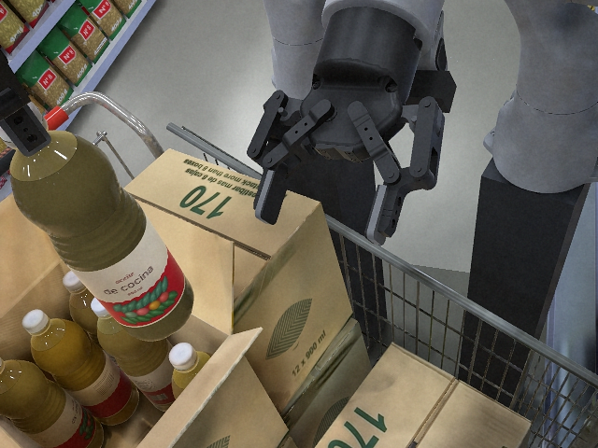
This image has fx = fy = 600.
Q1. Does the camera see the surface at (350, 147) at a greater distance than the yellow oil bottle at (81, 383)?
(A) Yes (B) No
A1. B

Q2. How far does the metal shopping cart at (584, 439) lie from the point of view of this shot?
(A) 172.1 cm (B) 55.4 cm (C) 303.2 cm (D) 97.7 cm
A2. D

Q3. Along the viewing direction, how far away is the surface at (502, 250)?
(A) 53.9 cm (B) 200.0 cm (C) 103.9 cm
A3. C

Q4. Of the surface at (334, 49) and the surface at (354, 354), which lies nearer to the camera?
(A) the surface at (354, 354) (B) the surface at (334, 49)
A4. B

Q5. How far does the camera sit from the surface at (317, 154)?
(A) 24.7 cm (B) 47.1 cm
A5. B

